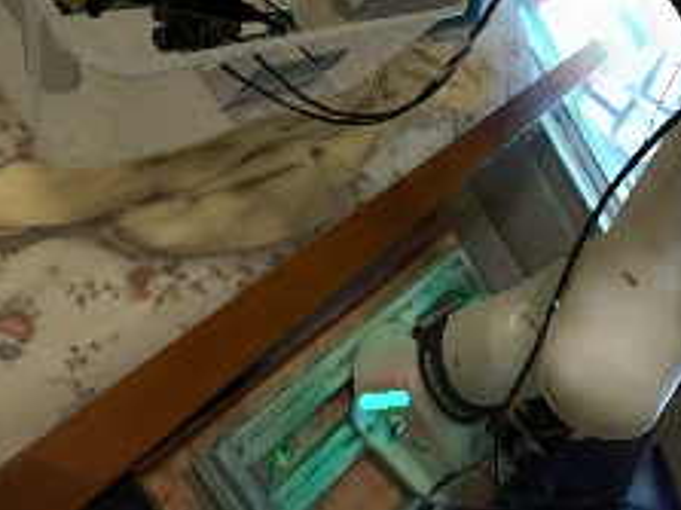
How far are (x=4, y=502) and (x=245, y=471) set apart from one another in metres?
0.201

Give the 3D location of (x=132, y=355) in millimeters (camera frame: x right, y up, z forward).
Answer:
(-203, -101, 683)

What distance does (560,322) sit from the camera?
0.443 meters

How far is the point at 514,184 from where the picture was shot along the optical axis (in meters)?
1.858

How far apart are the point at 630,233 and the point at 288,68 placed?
1.411 ft

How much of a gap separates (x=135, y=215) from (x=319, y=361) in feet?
0.830

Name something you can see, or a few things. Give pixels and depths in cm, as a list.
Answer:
- cream cloth (245,200): 75.8 cm

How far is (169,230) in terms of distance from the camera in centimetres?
70.5

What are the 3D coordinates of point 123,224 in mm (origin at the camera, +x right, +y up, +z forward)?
(-215, 36, 680)

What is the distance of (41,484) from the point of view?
0.501 metres

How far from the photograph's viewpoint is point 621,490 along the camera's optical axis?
2.121ft

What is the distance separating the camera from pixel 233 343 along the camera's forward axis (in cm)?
61.0

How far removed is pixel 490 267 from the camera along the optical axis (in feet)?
6.780

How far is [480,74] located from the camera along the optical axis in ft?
3.709

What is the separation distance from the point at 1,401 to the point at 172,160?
0.972 feet
